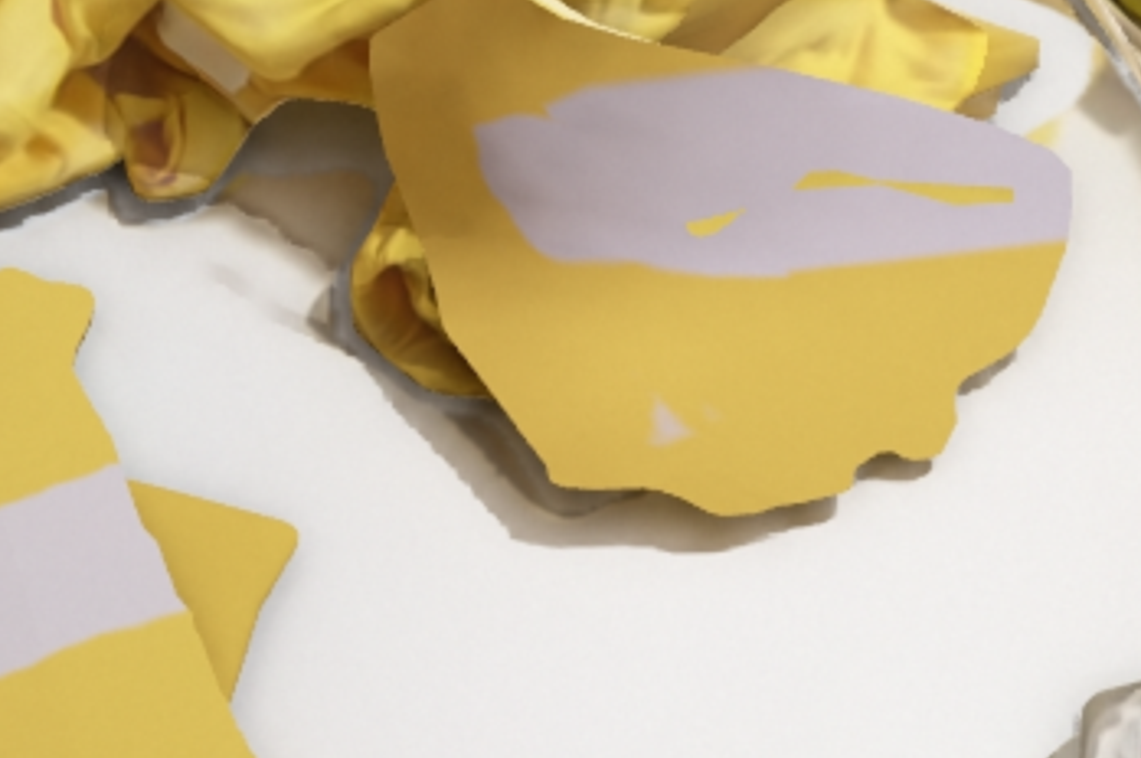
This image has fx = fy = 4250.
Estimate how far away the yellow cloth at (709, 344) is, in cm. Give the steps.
Physical size: about 14.0 cm
Edge pixels: (708, 512), (712, 56)
Apparent size = sqrt((712 - 708)^2 + (512 - 56)^2) = 456 px
Distance = focal length * physical size / apparent size = 4250 * 14.0 / 456 = 130.5 cm
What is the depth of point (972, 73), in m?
1.386
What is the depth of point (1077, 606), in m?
1.331
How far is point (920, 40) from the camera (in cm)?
138.6
